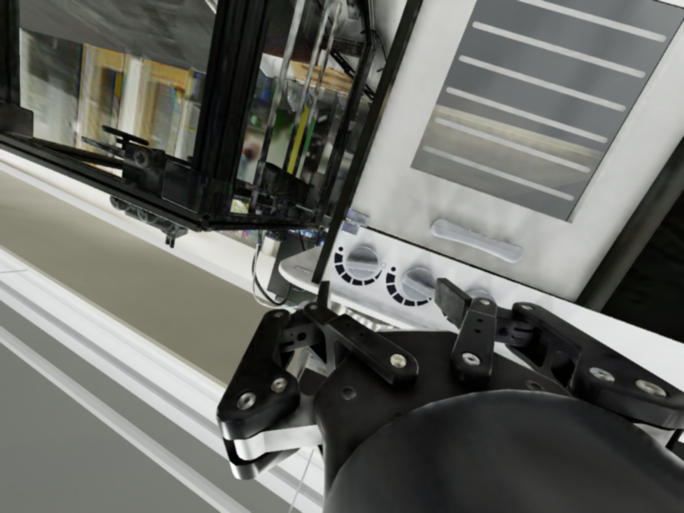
Let me know the depth of the hob knob located at (415, 278). (Unit: meters)
Around 0.234 meters.
Which object, the spot at (679, 237) or the spot at (423, 342), has more distance to the camera?
The spot at (679, 237).
depth of the spot at (333, 85) relative to the spot at (304, 18), how much more
(Unit: meters)
Around 0.273 meters.
The spot at (440, 307) nearer to the lens than the spot at (361, 398)?
No.
Tell me the distance from the camera to the spot at (615, 103). (Unit: meters)
Around 0.203 meters.
Now find how far the spot at (440, 307) is from the hob knob located at (415, 278). (Unit: meters)
Around 0.086 meters.
